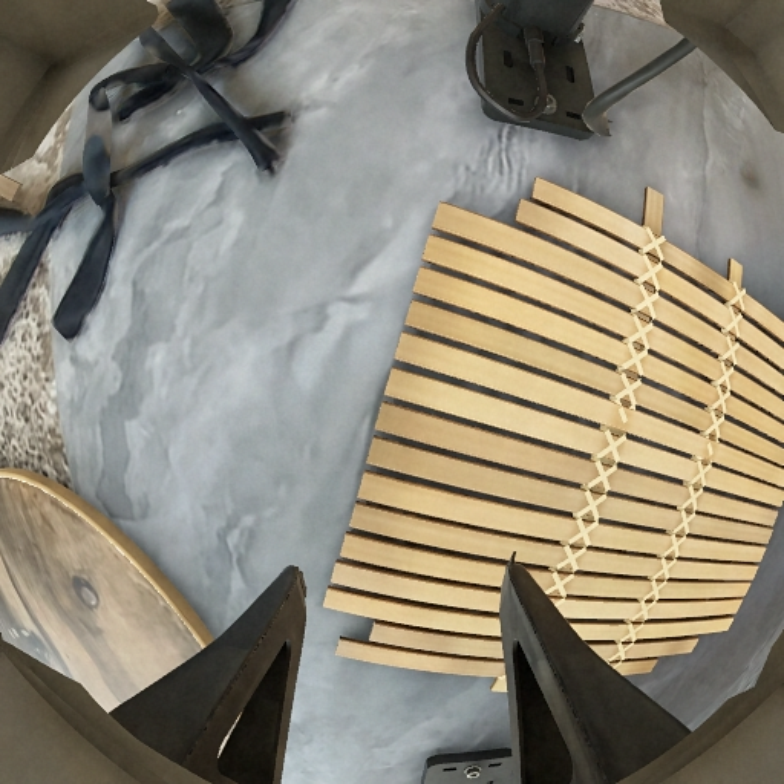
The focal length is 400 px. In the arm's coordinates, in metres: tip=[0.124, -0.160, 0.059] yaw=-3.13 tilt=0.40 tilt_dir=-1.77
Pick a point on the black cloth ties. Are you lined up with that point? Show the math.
Black cloth ties: at (199, 25)
Spot straight below the gripper: (392, 482)
Offset right in the image: about -0.126 m
Offset up in the image: about 0.283 m
Image right, in the arm's axes = (cos(yaw), sin(yaw)) = (cos(-3.13), sin(-3.13)) = (-1.000, -0.012)
Image up, in the arm's axes = (-sin(yaw), cos(yaw)) = (0.012, -1.000)
Move = offset right * image right + offset up * image up = -0.126 * (-1.000, -0.012) + 0.283 * (0.012, -1.000) = (0.129, -0.281) m
Goal = tip + move = (0.124, -0.160) + (0.129, -0.281) = (0.253, -0.441) m
Distance to move = sqrt(0.129^2 + (-0.281)^2) = 0.309 m
Lined up (within 0.02 m)? 0.309 >= 0.02, so no
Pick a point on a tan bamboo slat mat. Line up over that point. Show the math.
Tan bamboo slat mat: at (604, 472)
Spot straight below the gripper: (392, 482)
Offset right in the image: about 0.114 m
Offset up in the image: about 0.001 m
Image right, in the arm's axes = (cos(yaw), sin(yaw)) = (cos(-3.13), sin(-3.13)) = (-1.000, -0.012)
Image up, in the arm's axes = (-sin(yaw), cos(yaw)) = (0.012, -1.000)
Move = offset right * image right + offset up * image up = 0.114 * (-1.000, -0.012) + 0.001 * (0.012, -1.000) = (-0.114, -0.002) m
Goal = tip + move = (0.124, -0.160) + (-0.114, -0.002) = (0.010, -0.162) m
Distance to move = sqrt((-0.114)^2 + (-0.002)^2) = 0.114 m
Lined up before the move (within 0.02 m)? 0.114 >= 0.02, so no
